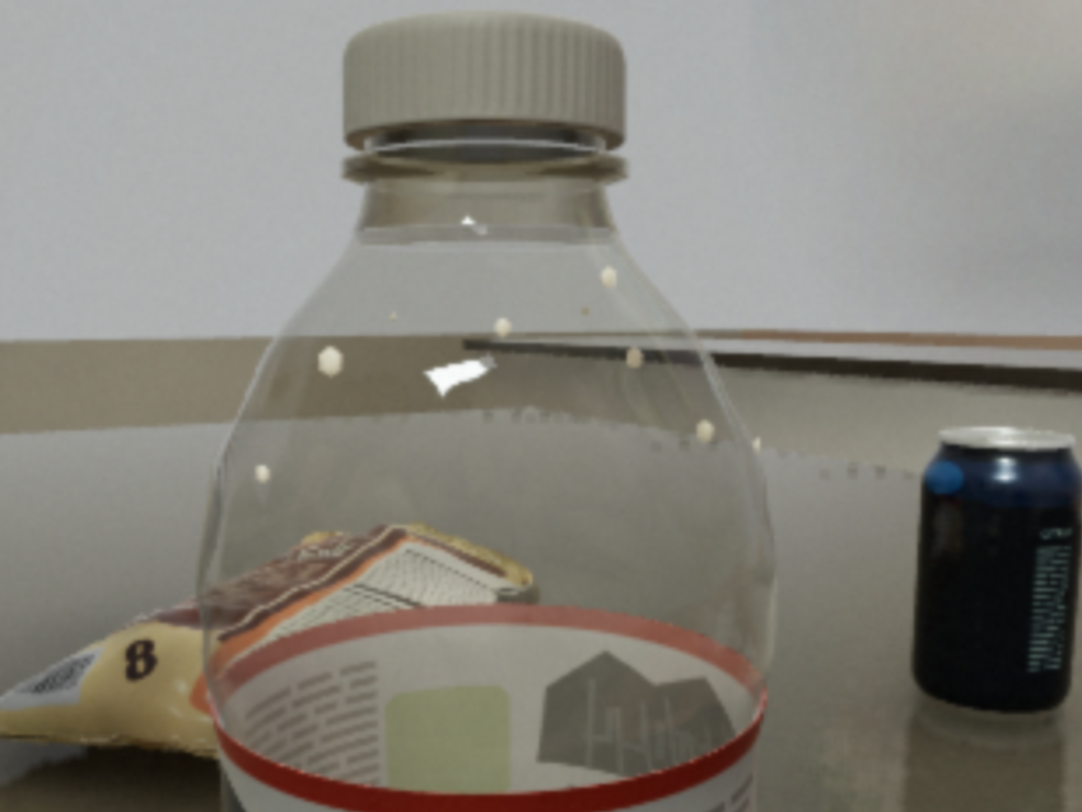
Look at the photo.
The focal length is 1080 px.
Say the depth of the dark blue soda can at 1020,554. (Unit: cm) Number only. 44.5
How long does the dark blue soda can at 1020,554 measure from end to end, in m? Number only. 0.125
